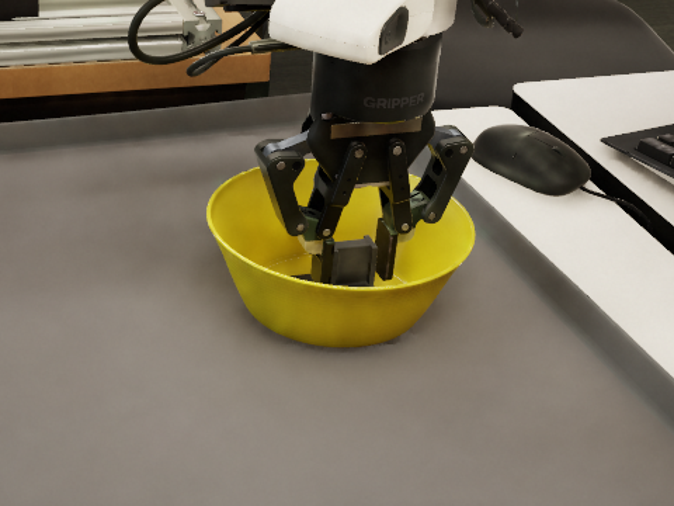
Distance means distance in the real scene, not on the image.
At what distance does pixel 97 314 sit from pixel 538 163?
0.400m

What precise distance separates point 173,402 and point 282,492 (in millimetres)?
103

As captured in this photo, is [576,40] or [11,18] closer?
[11,18]

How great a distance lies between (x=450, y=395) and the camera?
888 mm

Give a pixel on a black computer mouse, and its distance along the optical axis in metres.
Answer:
(518, 149), 1.160 metres

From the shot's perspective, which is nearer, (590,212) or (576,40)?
(590,212)

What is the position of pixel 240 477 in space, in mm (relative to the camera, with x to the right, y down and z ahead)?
(-54, 126, 801)

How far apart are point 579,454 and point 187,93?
67.9 cm

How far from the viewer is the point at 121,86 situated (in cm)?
135.6

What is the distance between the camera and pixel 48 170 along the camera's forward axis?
110.6 centimetres

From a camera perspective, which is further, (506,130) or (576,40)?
(576,40)

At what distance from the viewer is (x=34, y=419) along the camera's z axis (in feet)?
2.726

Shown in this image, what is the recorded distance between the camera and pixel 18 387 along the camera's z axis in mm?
857

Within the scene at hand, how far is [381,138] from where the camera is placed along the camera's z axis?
87.5 cm

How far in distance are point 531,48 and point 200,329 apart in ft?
4.223

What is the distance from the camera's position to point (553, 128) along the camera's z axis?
1246 mm

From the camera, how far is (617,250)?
1.077 metres

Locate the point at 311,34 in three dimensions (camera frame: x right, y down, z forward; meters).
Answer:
(-0.014, -0.118, 0.769)
